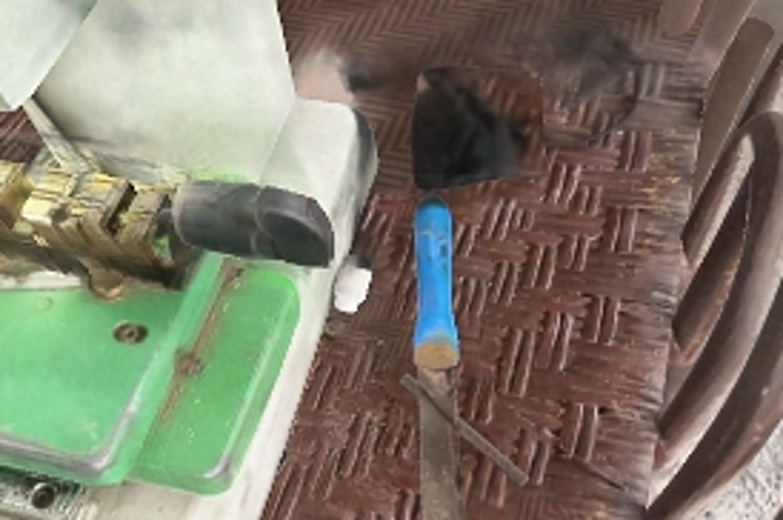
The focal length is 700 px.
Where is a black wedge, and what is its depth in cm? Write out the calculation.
Position in the image: (452, 150)
Endpoints: (412, 128), (542, 128)
Size in pixels = 542 - 412 = 130 px
Actual size ≈ 8.5 cm
Distance = focal length × actual size / size in pixels = 700 × 8.5 / 130 = 45.8 cm
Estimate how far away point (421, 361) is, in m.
0.377
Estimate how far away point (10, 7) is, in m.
0.185
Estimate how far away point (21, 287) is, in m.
0.305
